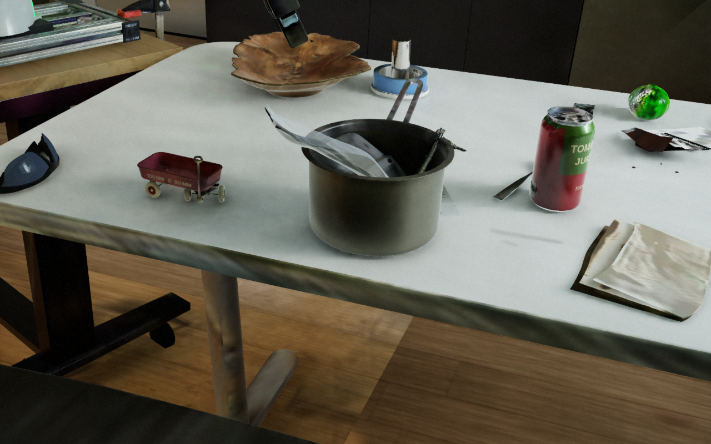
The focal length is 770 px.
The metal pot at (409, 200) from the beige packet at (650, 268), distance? 279 mm
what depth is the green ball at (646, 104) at 1252 mm
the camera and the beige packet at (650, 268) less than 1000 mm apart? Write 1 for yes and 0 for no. 1
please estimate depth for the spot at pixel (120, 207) 951 mm
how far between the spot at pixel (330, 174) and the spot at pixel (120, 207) 289 mm
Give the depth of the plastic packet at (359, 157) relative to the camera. 842 mm
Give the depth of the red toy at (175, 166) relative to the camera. 996 mm
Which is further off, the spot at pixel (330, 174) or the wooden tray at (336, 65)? The wooden tray at (336, 65)
